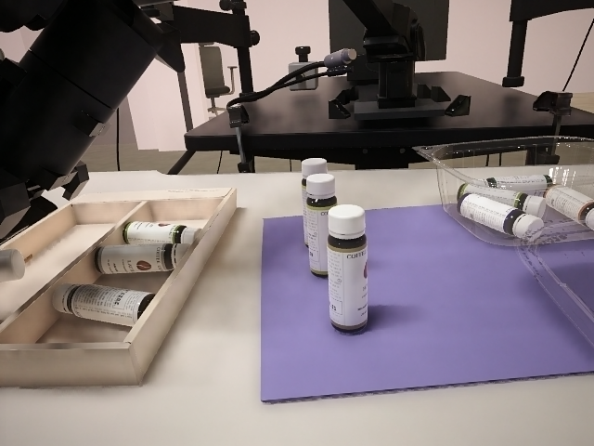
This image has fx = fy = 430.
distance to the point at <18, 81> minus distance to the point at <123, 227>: -0.168 m.
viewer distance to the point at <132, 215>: 0.431 m.
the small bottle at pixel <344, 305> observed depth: 0.260 m.
